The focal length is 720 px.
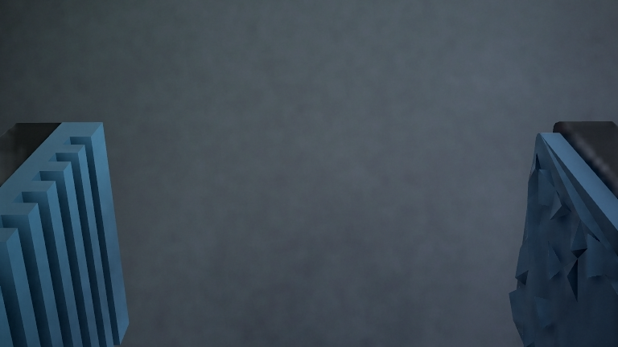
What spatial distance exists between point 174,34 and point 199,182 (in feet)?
0.118

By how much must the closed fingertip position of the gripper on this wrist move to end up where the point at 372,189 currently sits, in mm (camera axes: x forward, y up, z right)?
(86, 2, 14)

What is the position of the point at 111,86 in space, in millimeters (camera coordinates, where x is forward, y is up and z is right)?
(167, 20, -46)

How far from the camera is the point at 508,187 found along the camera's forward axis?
16.0 cm

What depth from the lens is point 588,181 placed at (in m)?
0.059

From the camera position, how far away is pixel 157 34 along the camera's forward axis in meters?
0.168

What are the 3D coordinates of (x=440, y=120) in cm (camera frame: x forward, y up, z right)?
(16.3, 1.2, 3.0)

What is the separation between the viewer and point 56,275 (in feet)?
0.194

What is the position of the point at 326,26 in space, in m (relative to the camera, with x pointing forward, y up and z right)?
(0.167, 0.034, 0.004)

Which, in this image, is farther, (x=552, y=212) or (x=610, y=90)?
(x=610, y=90)

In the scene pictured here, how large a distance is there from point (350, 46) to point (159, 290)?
7.1 cm

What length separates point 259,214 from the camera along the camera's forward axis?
16.1cm

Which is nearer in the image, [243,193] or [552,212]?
[552,212]

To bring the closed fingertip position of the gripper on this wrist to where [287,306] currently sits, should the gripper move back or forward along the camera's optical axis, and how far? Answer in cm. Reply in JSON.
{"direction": "forward", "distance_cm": 8.3}

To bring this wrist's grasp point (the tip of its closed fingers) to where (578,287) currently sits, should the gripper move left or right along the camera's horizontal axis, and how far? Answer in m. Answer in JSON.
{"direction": "right", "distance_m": 0.022}

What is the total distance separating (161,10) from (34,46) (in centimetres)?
3.1

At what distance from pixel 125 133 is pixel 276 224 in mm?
41

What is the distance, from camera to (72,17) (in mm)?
170

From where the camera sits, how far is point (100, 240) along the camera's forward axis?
0.072m

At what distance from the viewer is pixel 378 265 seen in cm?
15.9

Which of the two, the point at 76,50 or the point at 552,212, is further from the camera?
the point at 76,50

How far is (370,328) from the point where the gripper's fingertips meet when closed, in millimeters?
87

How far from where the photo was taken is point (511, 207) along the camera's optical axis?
0.159 m

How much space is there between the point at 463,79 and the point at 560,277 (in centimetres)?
10.6

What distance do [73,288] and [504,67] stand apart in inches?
4.88
